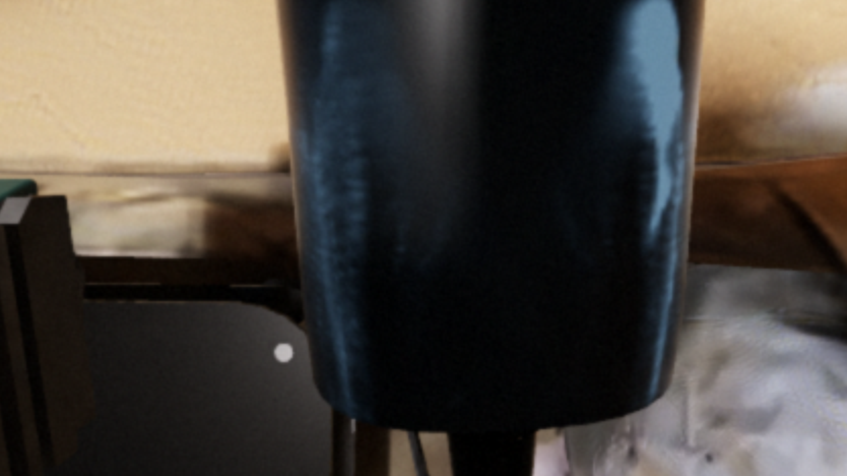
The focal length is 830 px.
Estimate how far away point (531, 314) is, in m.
0.105
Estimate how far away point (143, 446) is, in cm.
55.9
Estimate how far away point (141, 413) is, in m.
0.560
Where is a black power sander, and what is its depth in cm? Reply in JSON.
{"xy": [520, 133], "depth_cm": 9.8}
